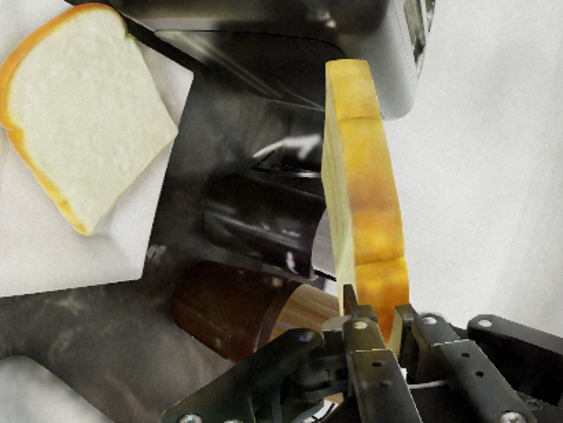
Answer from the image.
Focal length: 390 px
1. What is the Euclidean distance between the brown container at x=234, y=326 and the bread slice at x=364, y=175 (centimeters)? Round it.
25 cm
2. How wide does the hand have to open to take the dark jar at x=269, y=238 (centimeters)? Round it.
8 cm
3. Of the bread slice at x=364, y=175 and the dark jar at x=269, y=238, which has the smaller depth?
The bread slice
